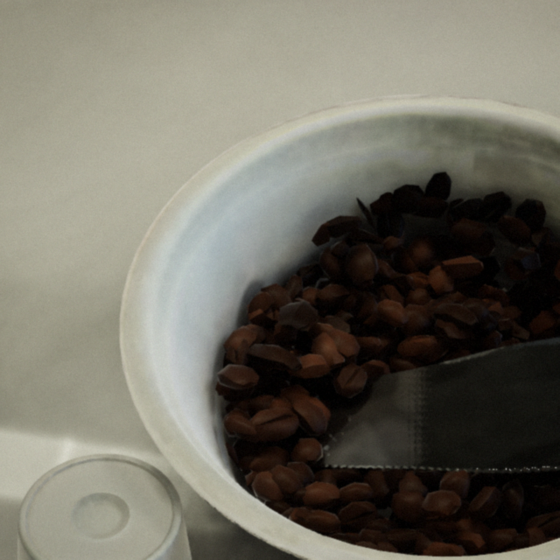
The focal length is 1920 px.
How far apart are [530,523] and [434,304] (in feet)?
0.245

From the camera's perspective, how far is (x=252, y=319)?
0.511 m

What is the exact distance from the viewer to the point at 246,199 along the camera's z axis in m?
0.507

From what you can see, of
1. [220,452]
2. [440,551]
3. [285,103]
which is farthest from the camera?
[285,103]

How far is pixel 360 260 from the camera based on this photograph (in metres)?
0.515

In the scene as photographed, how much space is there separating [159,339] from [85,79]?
0.162 meters

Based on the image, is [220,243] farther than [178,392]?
Yes

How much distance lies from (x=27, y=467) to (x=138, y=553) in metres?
0.086

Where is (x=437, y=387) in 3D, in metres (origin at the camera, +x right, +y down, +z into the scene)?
(0.040, 0.028, 0.494)

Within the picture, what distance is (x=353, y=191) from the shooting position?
20.62 inches

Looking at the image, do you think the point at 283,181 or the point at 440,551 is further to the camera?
the point at 283,181

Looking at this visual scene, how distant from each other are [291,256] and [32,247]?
0.086m

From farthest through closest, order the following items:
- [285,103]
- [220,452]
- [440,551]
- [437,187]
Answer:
[285,103], [437,187], [220,452], [440,551]

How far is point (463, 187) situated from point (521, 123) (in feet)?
0.081

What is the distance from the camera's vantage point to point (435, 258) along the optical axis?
529mm

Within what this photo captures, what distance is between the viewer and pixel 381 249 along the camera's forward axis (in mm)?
524

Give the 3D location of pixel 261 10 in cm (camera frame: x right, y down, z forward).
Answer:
(-0.6, -8.9, 63.0)

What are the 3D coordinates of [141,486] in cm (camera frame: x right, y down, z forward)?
(-3.2, 4.8, 44.8)

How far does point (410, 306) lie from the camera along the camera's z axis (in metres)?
0.511

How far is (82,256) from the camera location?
22.09 inches

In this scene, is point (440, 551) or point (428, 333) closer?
point (440, 551)

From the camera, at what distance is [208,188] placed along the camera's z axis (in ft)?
1.637

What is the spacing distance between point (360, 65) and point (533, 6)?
2.49 inches
